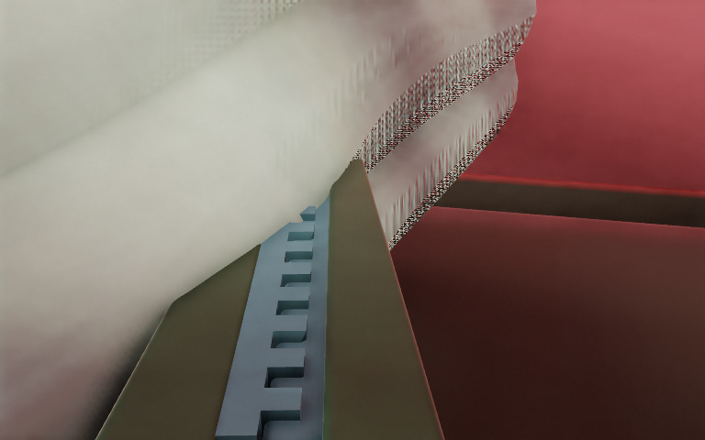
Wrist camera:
Seen from the camera, of the point at x=704, y=69 and the point at x=605, y=407 the further one is the point at x=704, y=69.
Ranking the point at x=416, y=49 and the point at x=575, y=334 by depth, the farther comes out as the point at x=575, y=334.
The depth of the point at x=579, y=437 is 0.164 meters.
Measured from the camera, the point at x=617, y=416 is 0.170 meters away.
The point at x=399, y=247 sits 0.255 meters from the camera.
